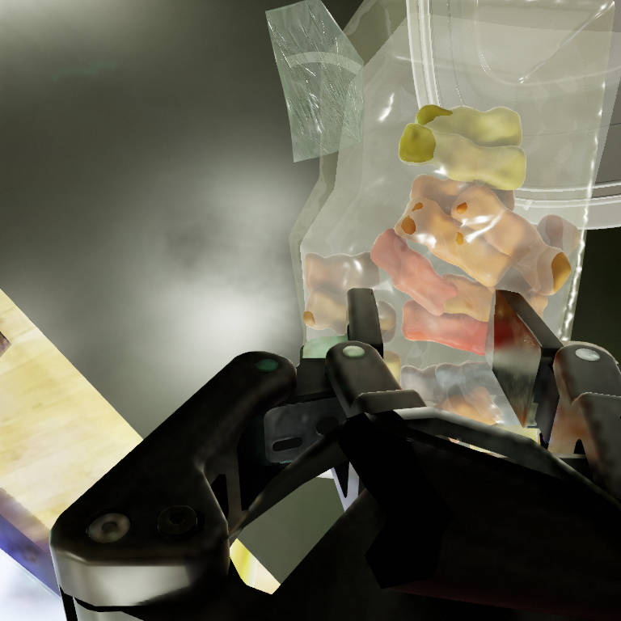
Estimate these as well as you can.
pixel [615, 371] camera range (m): 0.116
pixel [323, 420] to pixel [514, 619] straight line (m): 0.058
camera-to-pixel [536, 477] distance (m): 0.021
